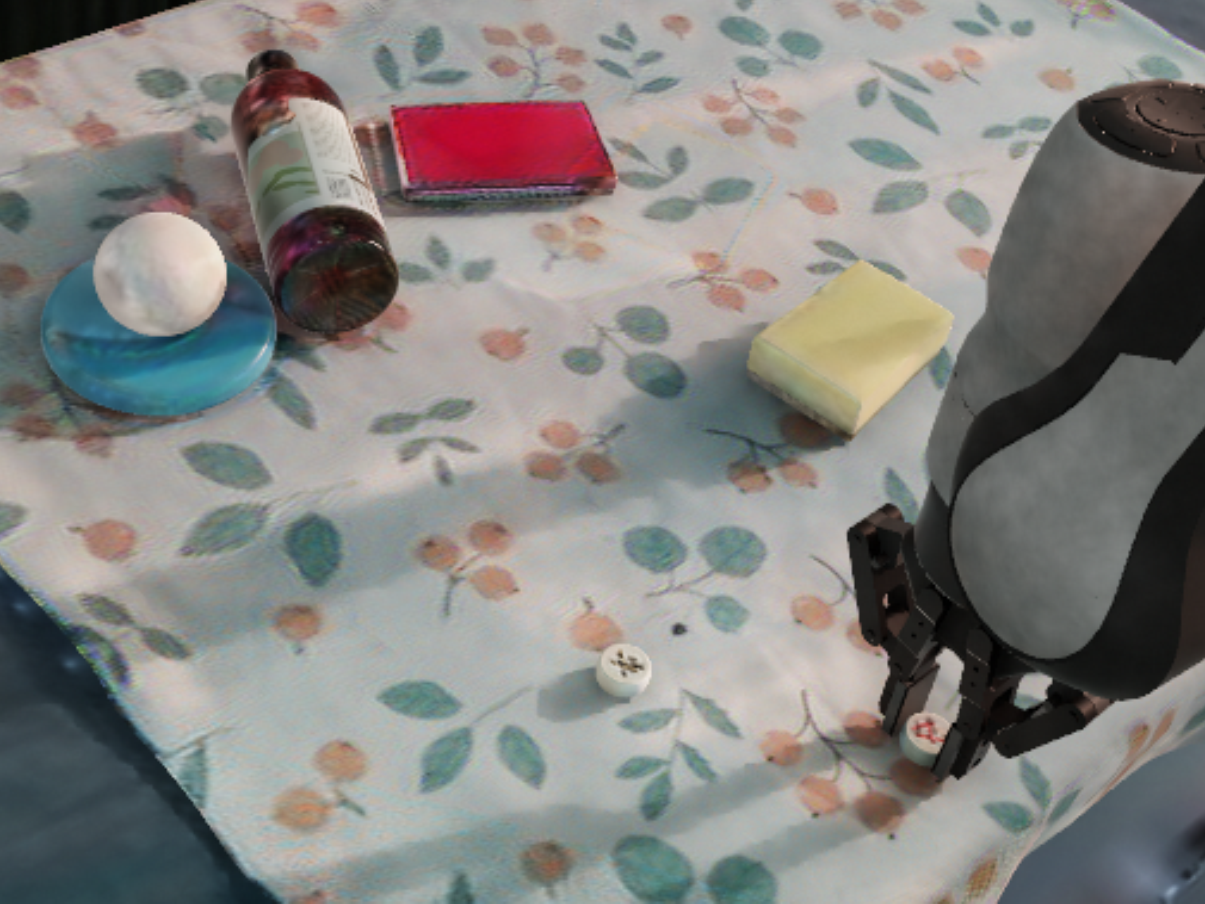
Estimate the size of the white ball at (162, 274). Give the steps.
Physical size ≈ 6.3 cm
Opposite edges: (93, 274), (226, 274)
Size in pixels = 226 − 93 = 133 px
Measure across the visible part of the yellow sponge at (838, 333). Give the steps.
Physical size ≈ 7.0 cm
Opposite edges: (805, 300), (898, 393)
Size in pixels = √((898 − 805)² + (393 − 300)²) = 132 px
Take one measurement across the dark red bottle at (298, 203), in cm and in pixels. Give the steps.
Physical size ≈ 6.4 cm
Opposite edges: (253, 219), (369, 180)
Size in pixels = √((369 − 253)² + (219 − 180)²) = 122 px
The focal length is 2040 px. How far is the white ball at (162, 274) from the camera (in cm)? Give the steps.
Distance = focal length × physical size / size in pixels = 2040 × 6.3 / 133 = 96.6 cm
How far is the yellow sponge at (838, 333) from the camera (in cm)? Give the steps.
Distance = focal length × physical size / size in pixels = 2040 × 7.0 / 132 = 108.2 cm
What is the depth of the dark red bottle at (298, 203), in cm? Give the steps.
Distance = focal length × physical size / size in pixels = 2040 × 6.4 / 122 = 107.0 cm
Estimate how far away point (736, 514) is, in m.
1.009
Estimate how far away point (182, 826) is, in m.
0.834
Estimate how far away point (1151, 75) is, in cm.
136.6
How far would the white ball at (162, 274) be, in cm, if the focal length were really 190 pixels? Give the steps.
Distance = focal length × physical size / size in pixels = 190 × 6.3 / 133 = 9.0 cm
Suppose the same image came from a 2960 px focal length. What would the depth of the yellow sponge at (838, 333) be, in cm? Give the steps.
Distance = focal length × physical size / size in pixels = 2960 × 7.0 / 132 = 157.0 cm
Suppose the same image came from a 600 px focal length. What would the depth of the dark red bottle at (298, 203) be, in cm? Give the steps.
Distance = focal length × physical size / size in pixels = 600 × 6.4 / 122 = 31.5 cm
